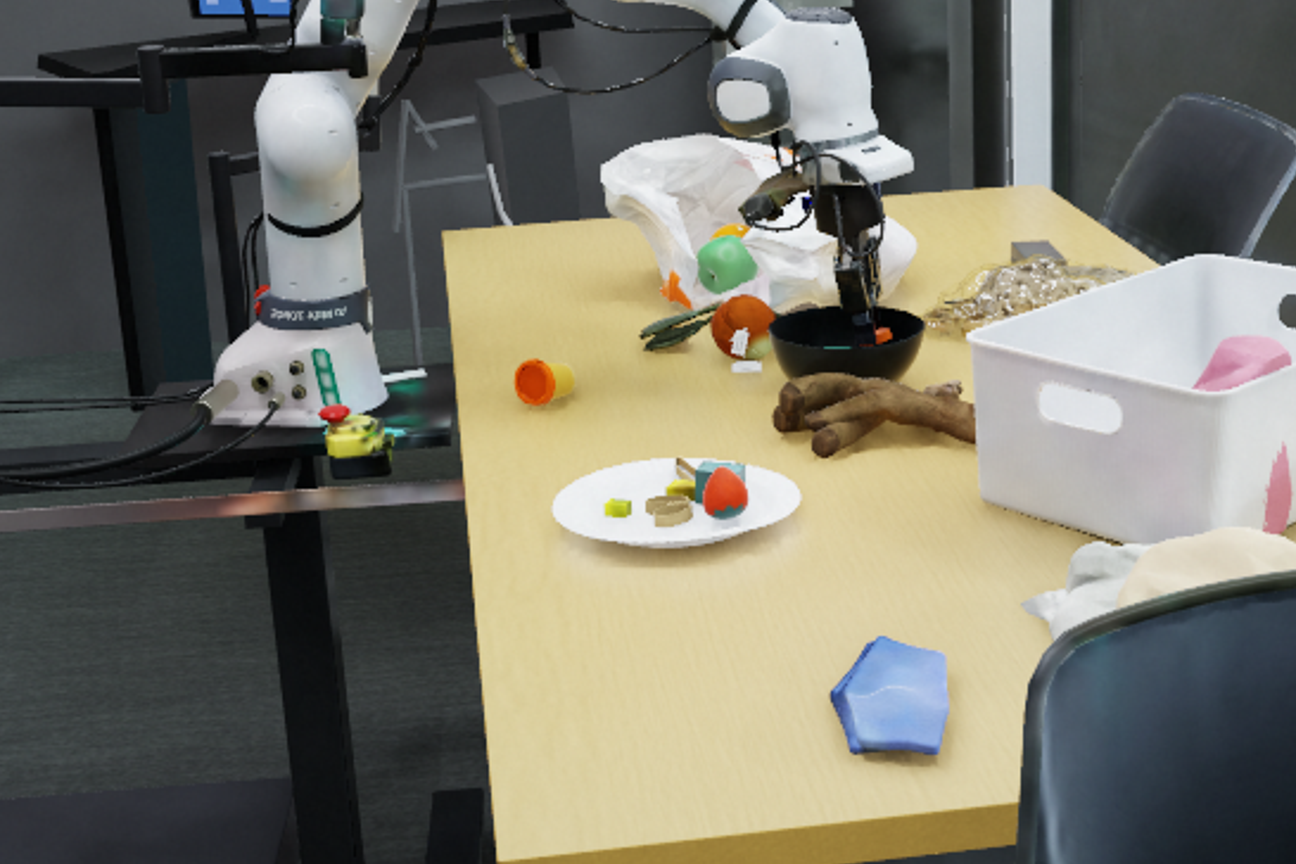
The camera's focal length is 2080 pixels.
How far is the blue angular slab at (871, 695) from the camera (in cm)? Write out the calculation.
True span ≈ 8.7 cm
Opposite edges: (828, 695), (947, 695)
Span in the image = 947 - 828 = 119 px
Distance from the camera = focal length * true span / span in the image = 2080 * 8.7 / 119 = 152.1 cm
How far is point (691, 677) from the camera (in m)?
1.581
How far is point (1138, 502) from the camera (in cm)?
175.3
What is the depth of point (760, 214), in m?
2.129
